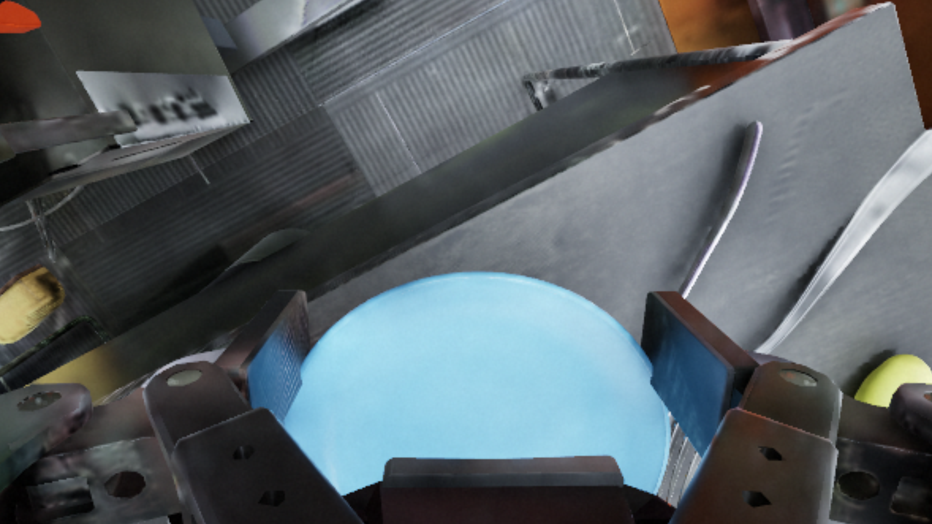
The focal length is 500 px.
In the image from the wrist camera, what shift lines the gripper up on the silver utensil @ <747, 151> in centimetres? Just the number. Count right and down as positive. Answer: (10.5, -3.6)
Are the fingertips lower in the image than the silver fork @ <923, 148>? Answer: yes
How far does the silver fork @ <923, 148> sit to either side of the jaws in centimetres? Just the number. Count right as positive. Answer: 18.0
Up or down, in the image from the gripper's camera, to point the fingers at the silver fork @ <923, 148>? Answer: up
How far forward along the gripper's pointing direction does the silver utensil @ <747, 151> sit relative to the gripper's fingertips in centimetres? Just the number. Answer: 6.1
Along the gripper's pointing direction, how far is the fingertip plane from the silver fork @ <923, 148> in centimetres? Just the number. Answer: 7.0
